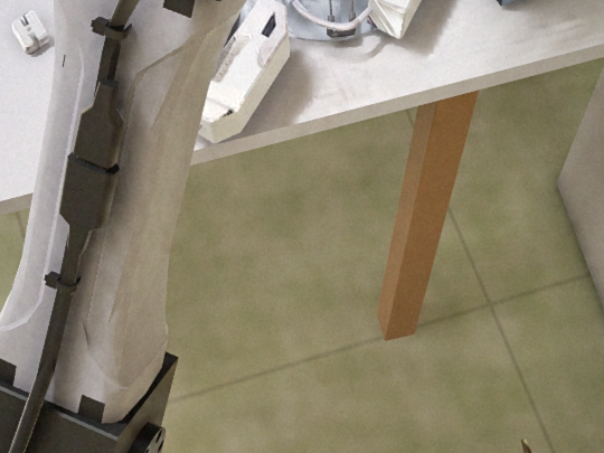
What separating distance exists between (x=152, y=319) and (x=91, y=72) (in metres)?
0.123

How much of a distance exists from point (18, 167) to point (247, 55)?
0.467 ft

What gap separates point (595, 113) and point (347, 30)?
0.528 m

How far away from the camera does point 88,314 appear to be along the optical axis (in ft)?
1.925

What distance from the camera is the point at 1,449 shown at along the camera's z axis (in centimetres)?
62.8

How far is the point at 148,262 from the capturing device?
58.8 cm

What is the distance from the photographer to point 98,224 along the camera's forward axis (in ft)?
1.804

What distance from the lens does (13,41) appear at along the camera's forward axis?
2.922 feet

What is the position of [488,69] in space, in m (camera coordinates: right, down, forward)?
(0.109, -0.092, 0.894)

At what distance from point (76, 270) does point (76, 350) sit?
0.041 m

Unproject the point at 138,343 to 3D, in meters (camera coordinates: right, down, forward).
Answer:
(-0.065, 0.047, 0.606)

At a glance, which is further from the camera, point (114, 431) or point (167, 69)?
point (114, 431)

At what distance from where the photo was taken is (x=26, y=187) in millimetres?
848

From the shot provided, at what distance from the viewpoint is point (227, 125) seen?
841mm

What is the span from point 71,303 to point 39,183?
4.9 centimetres

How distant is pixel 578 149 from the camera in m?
1.426

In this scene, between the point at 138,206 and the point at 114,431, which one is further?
the point at 114,431

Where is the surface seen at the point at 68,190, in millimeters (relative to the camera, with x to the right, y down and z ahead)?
(-83, -13, 546)

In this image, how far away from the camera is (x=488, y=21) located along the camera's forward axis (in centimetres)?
91.0

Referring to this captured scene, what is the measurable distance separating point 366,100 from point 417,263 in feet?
1.378
